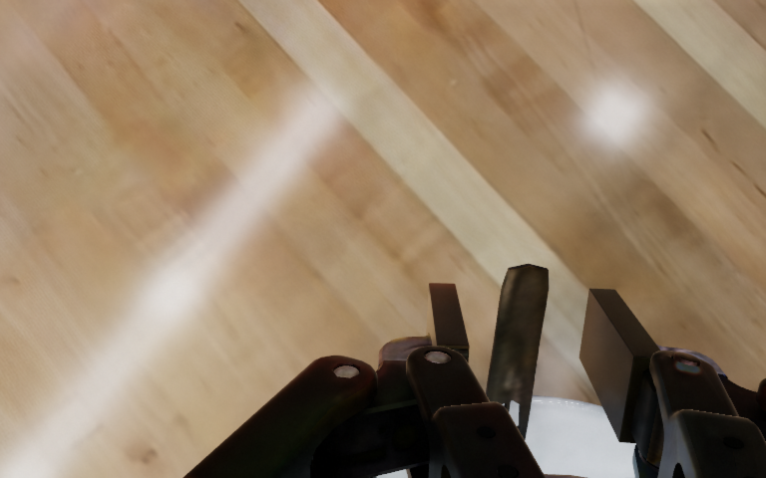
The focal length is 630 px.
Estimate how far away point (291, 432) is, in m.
0.100
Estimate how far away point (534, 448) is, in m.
0.203
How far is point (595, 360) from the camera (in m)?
0.156
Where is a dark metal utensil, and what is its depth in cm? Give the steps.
Pixel: (517, 299)
Edge pixels: (492, 346), (538, 353)
Size in the image = √((538 - 492)² + (353 - 346)²) = 47 px
Physical size ≈ 1.3 cm
Distance = focal length × physical size / size in the image = 630 × 1.3 / 47 = 17.4 cm
